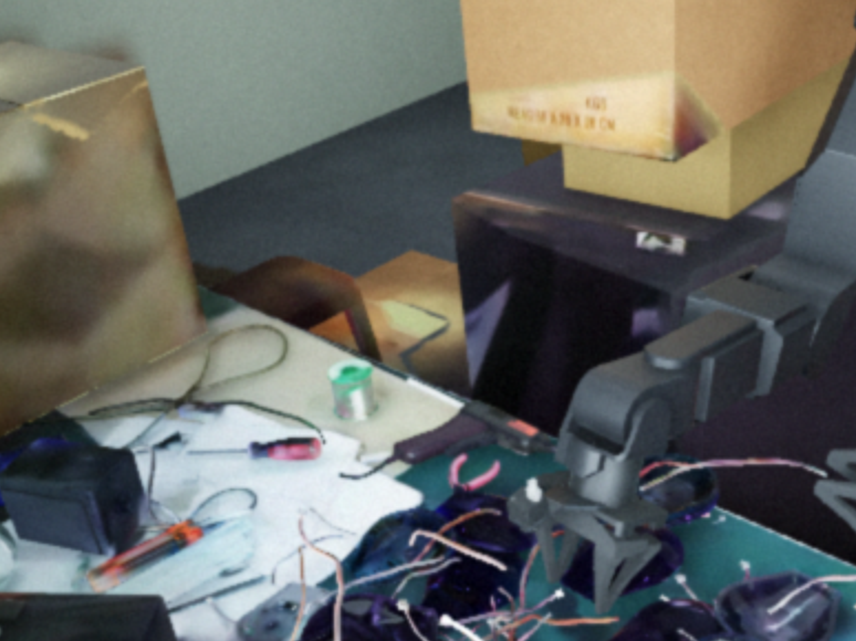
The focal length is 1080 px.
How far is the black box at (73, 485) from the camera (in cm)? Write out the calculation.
Physical size: about 11.6 cm
Endpoints: (65, 547), (79, 442)
Apparent size = sqrt((79 - 65)^2 + (547 - 442)^2) = 106 px
Distance = focal length * physical size / apparent size = 1080 * 11.6 / 106 = 118.2 cm
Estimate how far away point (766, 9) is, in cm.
128.9
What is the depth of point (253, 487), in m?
1.233
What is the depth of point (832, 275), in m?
1.105
